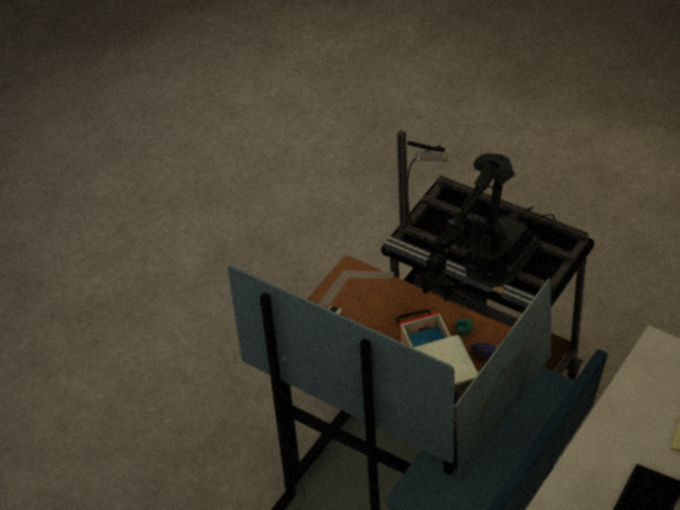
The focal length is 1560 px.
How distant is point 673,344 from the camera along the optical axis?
4241 mm

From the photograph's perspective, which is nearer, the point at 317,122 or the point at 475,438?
the point at 475,438

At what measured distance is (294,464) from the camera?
188.61 inches

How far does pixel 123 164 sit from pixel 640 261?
76.91 inches

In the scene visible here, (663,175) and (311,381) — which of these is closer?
(311,381)

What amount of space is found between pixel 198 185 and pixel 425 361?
206.2 centimetres

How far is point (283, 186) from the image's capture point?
5773mm

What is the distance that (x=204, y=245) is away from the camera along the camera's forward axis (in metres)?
5.585

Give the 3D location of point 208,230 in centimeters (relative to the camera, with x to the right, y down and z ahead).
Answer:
(-47.4, -9.0, 563.9)

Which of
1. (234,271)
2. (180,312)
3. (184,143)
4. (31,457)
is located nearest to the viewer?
(234,271)

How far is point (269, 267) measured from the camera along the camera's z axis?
5498 millimetres

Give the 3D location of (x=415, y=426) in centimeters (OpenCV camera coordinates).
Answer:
(20.3, 45.9, 417.9)

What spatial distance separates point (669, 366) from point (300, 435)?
1320 mm

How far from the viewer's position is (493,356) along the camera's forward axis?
4.136m

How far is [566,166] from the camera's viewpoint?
5769mm

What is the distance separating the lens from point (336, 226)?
5617mm

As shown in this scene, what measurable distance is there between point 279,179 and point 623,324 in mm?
1399

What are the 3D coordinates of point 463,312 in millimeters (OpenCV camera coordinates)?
(349, 163, 4409)

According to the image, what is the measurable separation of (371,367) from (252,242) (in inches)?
61.82

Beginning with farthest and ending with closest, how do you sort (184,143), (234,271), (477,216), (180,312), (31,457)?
(184,143) → (180,312) → (31,457) → (477,216) → (234,271)

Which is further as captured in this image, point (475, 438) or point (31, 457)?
point (31, 457)

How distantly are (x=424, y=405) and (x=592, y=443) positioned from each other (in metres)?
0.444

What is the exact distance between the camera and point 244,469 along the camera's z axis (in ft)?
16.115
